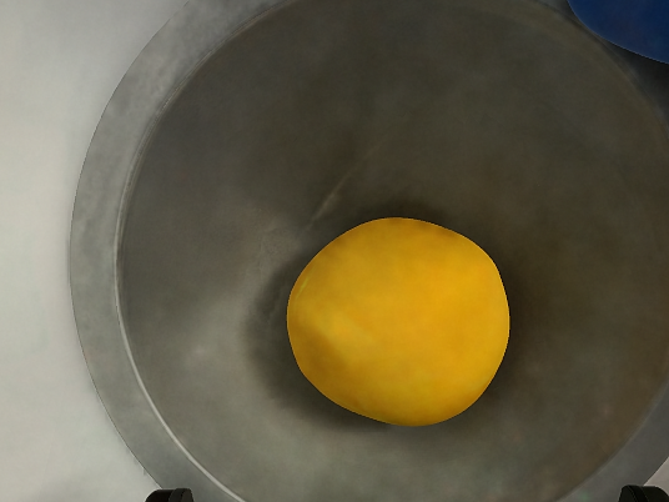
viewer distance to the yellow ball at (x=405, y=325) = 5.6 inches.
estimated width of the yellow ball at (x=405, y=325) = 2.4 inches.
